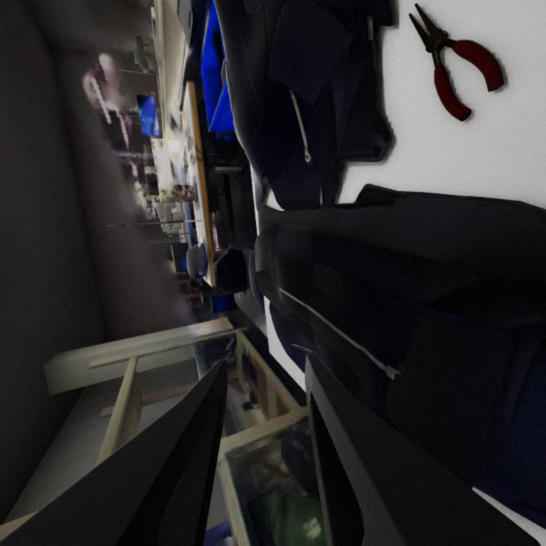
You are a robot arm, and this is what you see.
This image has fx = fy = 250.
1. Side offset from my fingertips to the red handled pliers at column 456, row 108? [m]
right: 0.152
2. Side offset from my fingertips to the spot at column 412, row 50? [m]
right: 0.137
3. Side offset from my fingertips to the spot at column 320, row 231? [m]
right: 0.082
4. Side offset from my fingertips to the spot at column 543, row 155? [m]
right: 0.184
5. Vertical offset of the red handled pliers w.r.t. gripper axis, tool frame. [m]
up: 0.123
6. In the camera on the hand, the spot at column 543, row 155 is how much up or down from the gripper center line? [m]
up: 0.088
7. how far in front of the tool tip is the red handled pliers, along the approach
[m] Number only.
0.150
